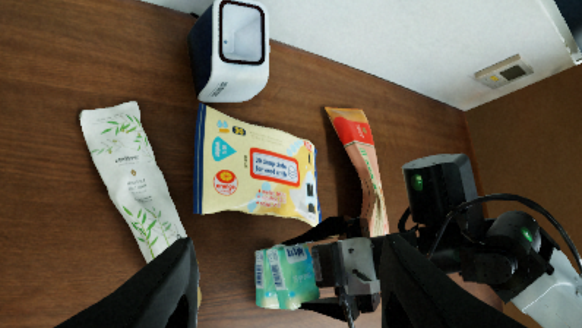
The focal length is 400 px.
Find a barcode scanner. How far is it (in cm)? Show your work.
Position in the image: (239, 76)
Edge pixels: (187, 48), (268, 48)
Size in pixels = 268 - 187 = 81 px
Actual size ≈ 10.7 cm
Depth = focal length * actual size / size in pixels = 400 * 10.7 / 81 = 52.8 cm
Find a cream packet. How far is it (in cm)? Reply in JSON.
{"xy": [280, 183], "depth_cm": 49.9}
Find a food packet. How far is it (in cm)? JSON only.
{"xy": [350, 122], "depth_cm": 65.3}
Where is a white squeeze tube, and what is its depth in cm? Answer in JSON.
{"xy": [127, 173], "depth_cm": 38.4}
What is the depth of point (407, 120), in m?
0.841
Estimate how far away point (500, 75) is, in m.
0.830
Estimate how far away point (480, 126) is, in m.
1.057
